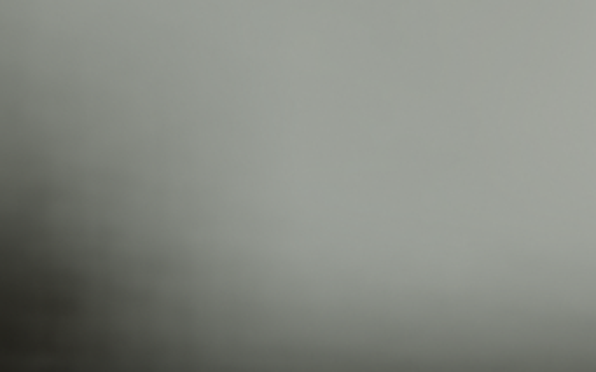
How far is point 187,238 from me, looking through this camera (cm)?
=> About 15.2 centimetres from the camera.
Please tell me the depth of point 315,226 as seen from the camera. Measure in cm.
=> I'd say 15.2 centimetres.
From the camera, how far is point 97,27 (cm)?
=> About 14.6 centimetres from the camera.
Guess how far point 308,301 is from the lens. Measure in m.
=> Depth: 0.154 metres.
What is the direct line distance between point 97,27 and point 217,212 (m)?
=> Approximately 0.022 metres.
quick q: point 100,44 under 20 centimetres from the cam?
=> yes
